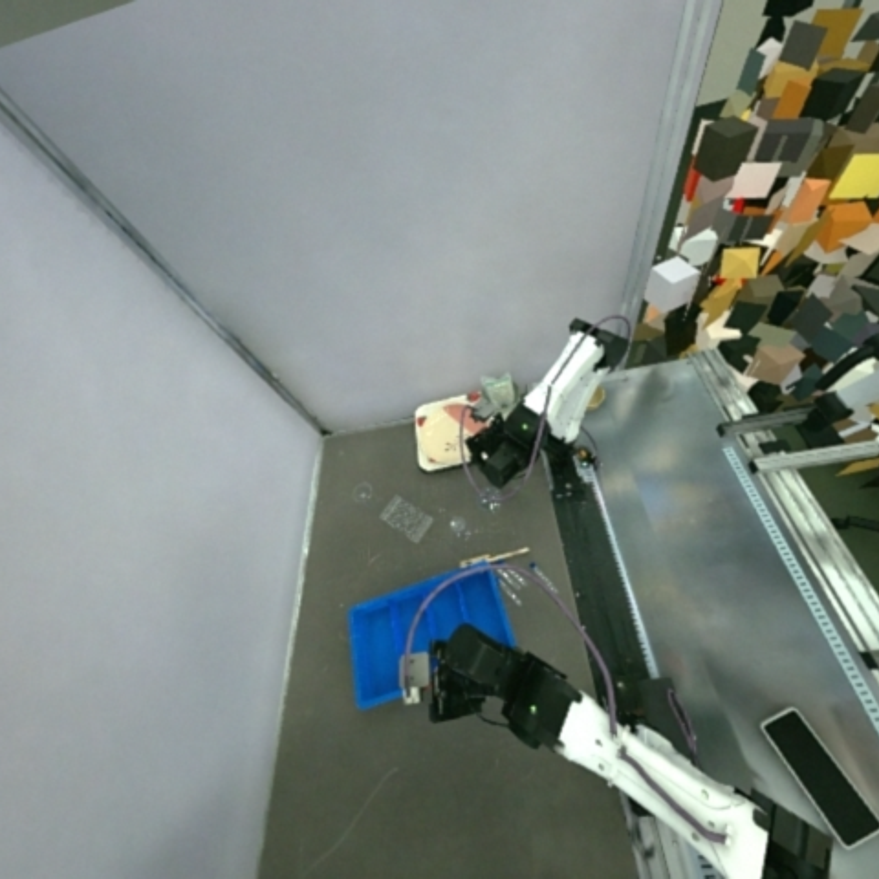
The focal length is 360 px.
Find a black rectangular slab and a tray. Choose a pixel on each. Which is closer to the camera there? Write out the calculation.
Black rectangular slab: pixel (856, 821), depth ≈ 58.5 cm
Tray: pixel (467, 398), depth ≈ 118.9 cm
Depths: 58.5 < 118.9
Answer: black rectangular slab
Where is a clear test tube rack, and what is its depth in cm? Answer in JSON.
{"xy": [396, 504], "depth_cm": 101.5}
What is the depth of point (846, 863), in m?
0.574
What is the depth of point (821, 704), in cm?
67.3
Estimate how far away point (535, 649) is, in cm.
80.4
